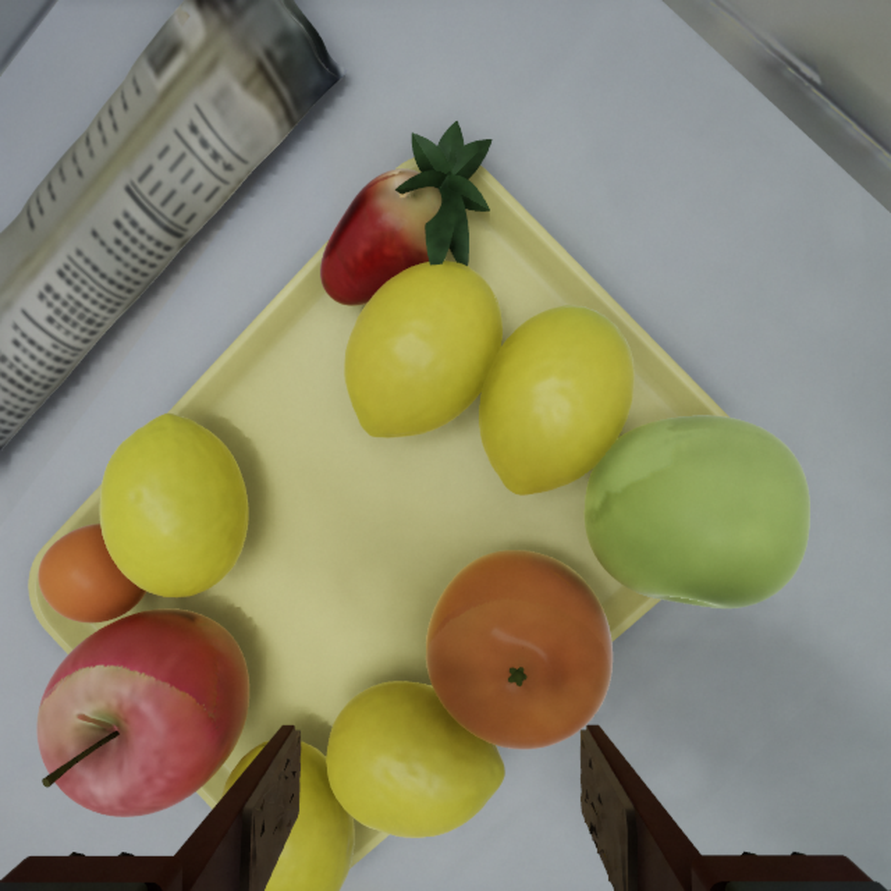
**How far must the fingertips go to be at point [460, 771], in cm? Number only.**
7.7

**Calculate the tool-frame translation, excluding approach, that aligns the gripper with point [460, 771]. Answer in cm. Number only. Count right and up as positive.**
(0.7, -3.4)

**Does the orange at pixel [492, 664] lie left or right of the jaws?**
right

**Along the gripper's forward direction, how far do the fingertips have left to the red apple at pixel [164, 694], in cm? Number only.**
6.7

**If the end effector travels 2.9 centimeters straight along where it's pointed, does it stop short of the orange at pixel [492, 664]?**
yes

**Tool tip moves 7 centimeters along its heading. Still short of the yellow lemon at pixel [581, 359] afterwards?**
no

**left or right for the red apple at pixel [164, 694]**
left

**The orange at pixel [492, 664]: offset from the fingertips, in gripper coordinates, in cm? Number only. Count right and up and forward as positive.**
(1.8, 1.3, 4.9)

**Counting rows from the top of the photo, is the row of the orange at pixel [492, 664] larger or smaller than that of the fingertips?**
smaller

